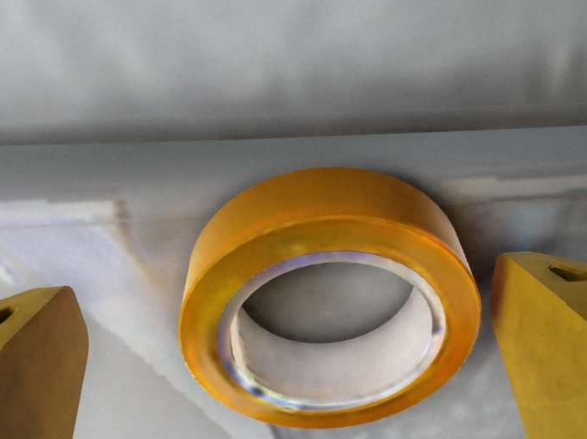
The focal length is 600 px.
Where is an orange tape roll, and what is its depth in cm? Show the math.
Location: (212, 323)
Endpoints: (183, 297), (479, 297)
Span in the image = 479 - 183 = 296 px
Physical span ≈ 4.5 cm
Distance = focal length × physical span / span in the image = 600 × 4.5 / 296 = 9.1 cm
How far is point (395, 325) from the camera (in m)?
0.110
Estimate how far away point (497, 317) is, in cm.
10.0
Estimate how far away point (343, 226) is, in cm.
8.3
